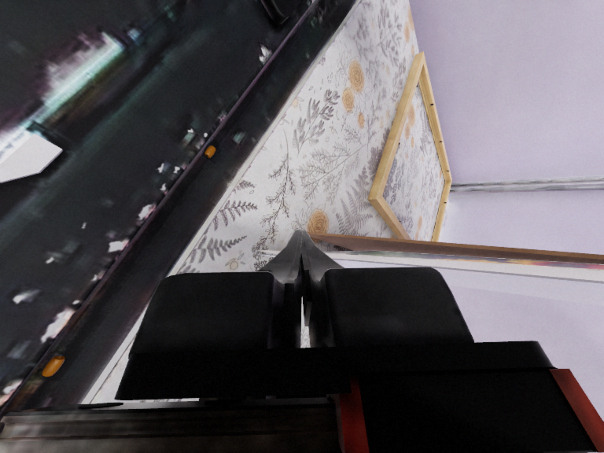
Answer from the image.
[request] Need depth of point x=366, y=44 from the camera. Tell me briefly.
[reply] Its depth is about 11.5 inches.
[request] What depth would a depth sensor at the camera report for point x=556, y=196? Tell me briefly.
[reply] About 23.5 inches from the camera.
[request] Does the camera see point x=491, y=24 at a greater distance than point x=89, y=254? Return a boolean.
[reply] true
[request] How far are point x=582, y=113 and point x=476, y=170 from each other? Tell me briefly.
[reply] Straight line: 9.5 inches.
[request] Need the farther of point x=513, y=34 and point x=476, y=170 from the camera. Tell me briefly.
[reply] Point x=476, y=170 is the more distant one.
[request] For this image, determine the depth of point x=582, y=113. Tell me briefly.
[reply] About 17.9 inches from the camera.
